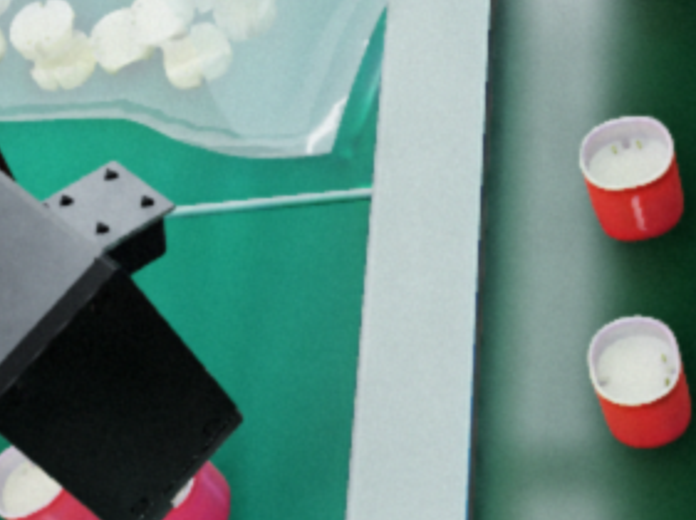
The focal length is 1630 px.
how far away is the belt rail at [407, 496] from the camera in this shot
539 millimeters.

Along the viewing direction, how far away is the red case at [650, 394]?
The camera is 517 millimeters from the red case at [650, 394].

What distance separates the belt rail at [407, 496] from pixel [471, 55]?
Somewhere around 176 millimeters.

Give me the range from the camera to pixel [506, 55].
Its depth is about 626 millimeters.

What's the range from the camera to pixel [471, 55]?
About 619 millimeters.

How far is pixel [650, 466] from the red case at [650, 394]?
That's roughly 29 millimeters.

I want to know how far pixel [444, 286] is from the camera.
Looks like 574 millimeters.

